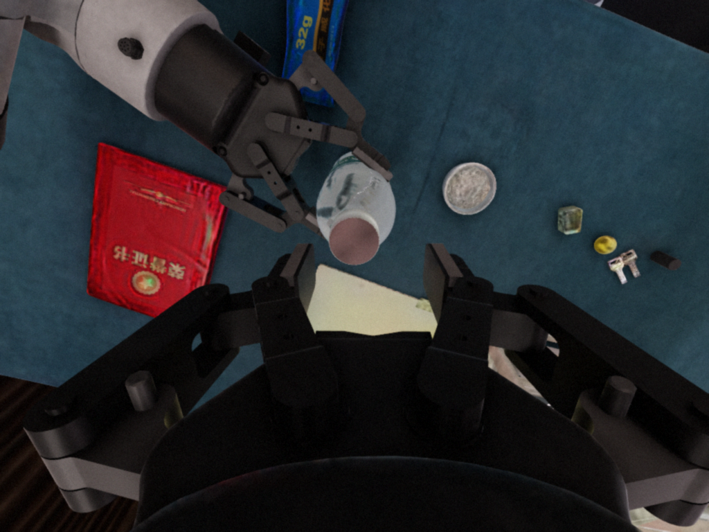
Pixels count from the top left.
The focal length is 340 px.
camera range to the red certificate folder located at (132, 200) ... 41 centimetres
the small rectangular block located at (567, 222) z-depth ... 40 centimetres
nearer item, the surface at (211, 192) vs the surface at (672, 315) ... the surface at (211, 192)
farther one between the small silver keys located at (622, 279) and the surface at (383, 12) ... the small silver keys located at (622, 279)
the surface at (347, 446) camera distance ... 6 centimetres
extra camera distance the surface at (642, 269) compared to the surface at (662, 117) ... 7 centimetres
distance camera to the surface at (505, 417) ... 6 centimetres
